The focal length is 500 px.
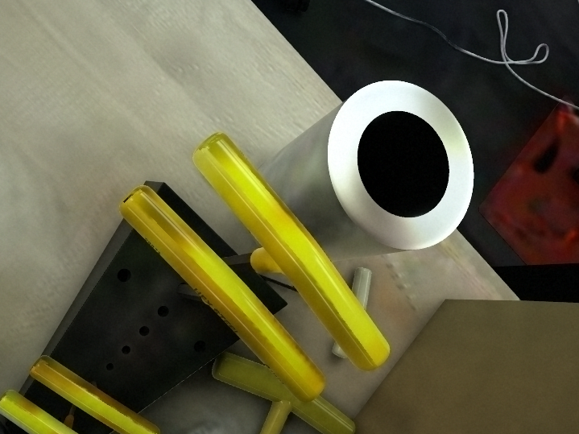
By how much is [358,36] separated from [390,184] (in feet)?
4.338

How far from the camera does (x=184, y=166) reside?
0.403 meters

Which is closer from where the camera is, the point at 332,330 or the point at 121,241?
the point at 332,330

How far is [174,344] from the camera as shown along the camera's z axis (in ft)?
1.144

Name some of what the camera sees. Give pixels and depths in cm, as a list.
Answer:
- medium yellow handled hex key (252, 318): 21.4 cm
- short yellow handled hex key (88, 394): 24.6 cm
- hollow cylinder (405, 192): 34.5 cm

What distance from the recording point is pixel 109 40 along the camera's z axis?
15.50 inches

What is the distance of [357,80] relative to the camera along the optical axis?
1541mm

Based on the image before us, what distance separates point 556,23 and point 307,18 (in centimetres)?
100.3

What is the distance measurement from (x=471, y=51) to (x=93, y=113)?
5.314 ft

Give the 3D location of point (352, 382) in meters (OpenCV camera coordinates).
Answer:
(0.054, 0.144, 0.435)

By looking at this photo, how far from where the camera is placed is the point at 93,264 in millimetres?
365

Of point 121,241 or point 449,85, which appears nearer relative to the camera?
point 121,241

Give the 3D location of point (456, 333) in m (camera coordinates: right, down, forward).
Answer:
(0.139, 0.097, 0.426)

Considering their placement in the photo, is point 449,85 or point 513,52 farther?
point 513,52

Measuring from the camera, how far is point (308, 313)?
428mm

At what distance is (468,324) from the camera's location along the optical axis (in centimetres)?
42.5

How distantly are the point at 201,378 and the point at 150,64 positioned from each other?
10.16 inches

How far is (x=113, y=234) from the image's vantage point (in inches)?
14.73
